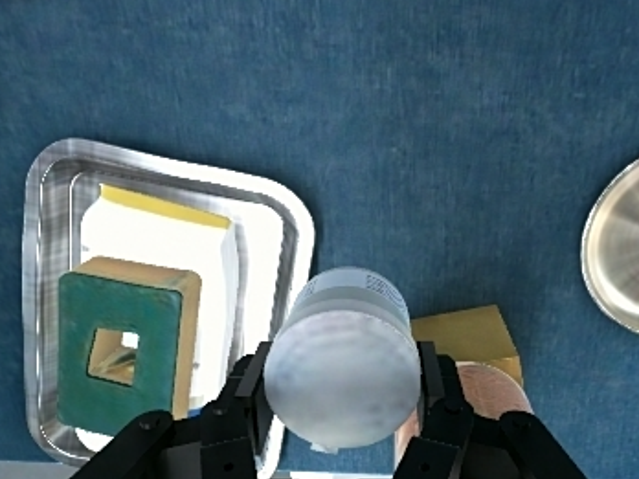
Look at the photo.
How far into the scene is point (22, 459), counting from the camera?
441 mm
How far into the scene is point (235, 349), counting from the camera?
378 mm
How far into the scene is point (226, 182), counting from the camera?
322 mm
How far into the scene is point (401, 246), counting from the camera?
337 mm
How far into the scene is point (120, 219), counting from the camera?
306 mm
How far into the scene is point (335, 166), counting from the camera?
326 mm
